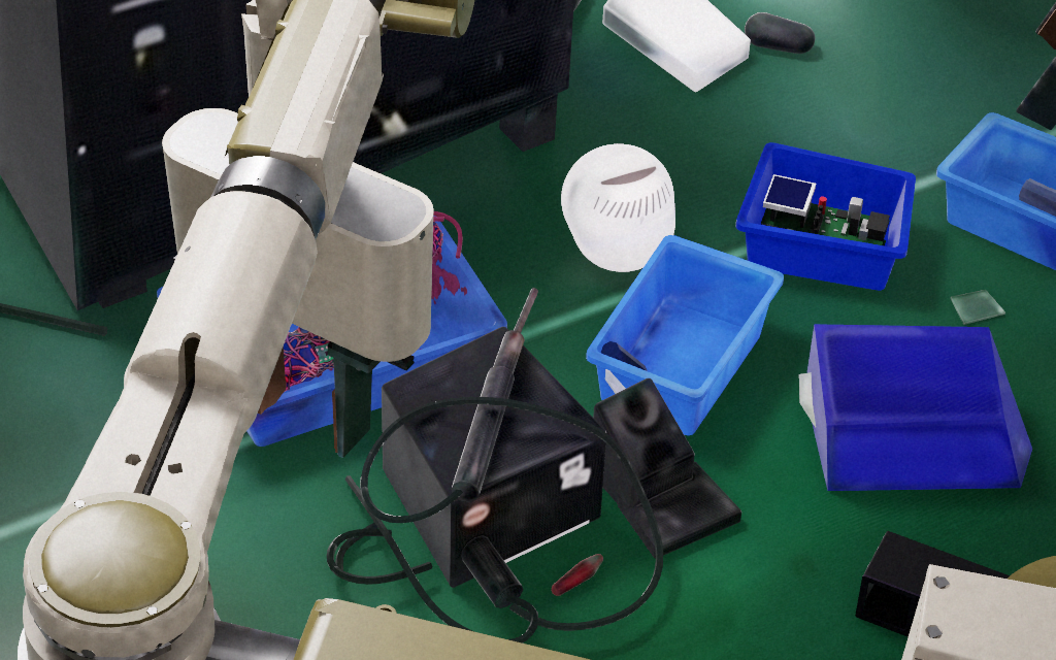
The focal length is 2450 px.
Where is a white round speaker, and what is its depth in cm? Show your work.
Location: (627, 226)
Opposite edges: (571, 232), (671, 182)
Apparent size = sqrt((671 - 571)^2 + (232 - 182)^2) = 112 px
Physical size: about 8.1 cm
Distance from the camera = focal length * physical size / apparent size = 2450 * 8.1 / 112 = 177.2 cm
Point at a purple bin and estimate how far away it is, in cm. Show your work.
Location: (899, 405)
Opposite edges: (802, 407), (1017, 407)
Apparent size = 1017 - 802 = 215 px
Physical size: about 14.5 cm
Distance from the camera = focal length * physical size / apparent size = 2450 * 14.5 / 215 = 165.2 cm
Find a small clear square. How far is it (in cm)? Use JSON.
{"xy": [984, 301], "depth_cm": 178.5}
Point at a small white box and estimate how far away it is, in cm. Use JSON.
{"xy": [715, 48], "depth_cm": 197.5}
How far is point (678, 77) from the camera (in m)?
1.974
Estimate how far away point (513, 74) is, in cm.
184.1
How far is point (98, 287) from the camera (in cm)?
173.2
